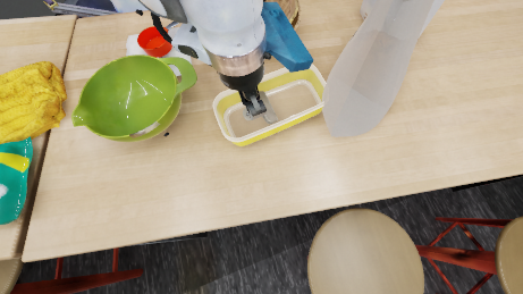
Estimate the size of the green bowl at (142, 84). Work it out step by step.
Actual span ≈ 19.4 cm
Edge pixels: (91, 76), (177, 114)
Span in pixels = √((177 − 91)² + (114 − 76)²) = 94 px
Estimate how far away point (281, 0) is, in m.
0.672
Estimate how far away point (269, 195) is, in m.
0.515
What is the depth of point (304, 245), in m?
1.350
